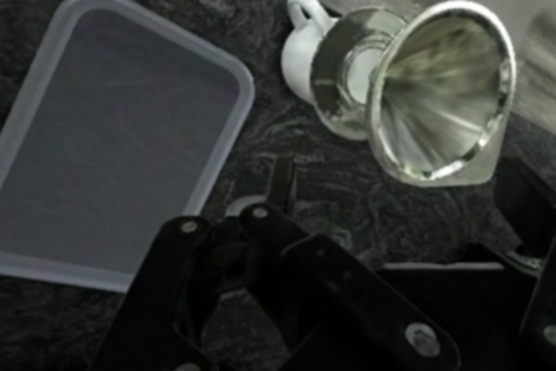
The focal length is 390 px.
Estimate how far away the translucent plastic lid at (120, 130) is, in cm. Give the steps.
Actual size ≈ 22.0 cm
Endpoints: (52, 282), (170, 21)
Size in pixels = √((170 − 52)² + (282 − 21)²) = 286 px
Distance from the camera = focal length × actual size / size in pixels = 390 × 22.0 / 286 = 30.0 cm
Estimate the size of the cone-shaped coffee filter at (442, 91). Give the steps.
Actual size ≈ 10.9 cm
Endpoints: (420, 186), (464, 0)
Size in pixels = √((464 − 420)² + (186 − 0)²) = 191 px
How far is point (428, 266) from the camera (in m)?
0.098
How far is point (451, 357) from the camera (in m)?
0.067
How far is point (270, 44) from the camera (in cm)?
34.7
